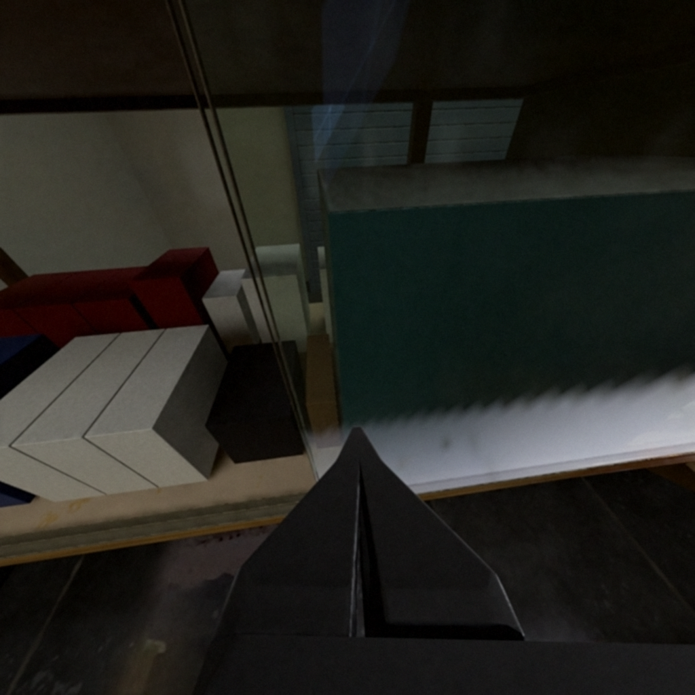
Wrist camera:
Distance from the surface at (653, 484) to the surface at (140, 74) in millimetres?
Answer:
1820 mm.
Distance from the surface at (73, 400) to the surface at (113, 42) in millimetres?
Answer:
321 mm.
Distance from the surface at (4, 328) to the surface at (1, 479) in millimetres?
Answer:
300 mm.
